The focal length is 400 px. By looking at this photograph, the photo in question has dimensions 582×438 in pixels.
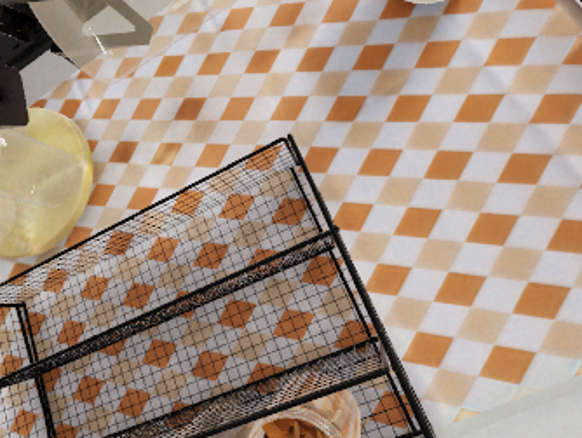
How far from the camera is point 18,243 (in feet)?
1.651

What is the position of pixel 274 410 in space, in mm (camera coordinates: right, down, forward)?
(-13, 121, 258)

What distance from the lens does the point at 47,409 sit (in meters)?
0.463

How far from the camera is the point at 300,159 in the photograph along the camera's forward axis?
0.351 m

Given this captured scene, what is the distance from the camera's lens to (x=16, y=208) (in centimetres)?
51.2

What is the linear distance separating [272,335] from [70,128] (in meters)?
0.387

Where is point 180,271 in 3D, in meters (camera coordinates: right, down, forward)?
(-0.134, 0.062, 0.458)

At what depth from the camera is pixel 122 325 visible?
32.7 cm

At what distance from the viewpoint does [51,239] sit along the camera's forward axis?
495 millimetres

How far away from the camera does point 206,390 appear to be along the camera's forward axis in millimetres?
432

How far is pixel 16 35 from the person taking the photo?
0.269m

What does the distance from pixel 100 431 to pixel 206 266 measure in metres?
0.230

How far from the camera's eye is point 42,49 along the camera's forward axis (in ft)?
1.885

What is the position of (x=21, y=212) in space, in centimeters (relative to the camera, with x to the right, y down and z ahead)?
(-37.8, -0.9, 51.0)
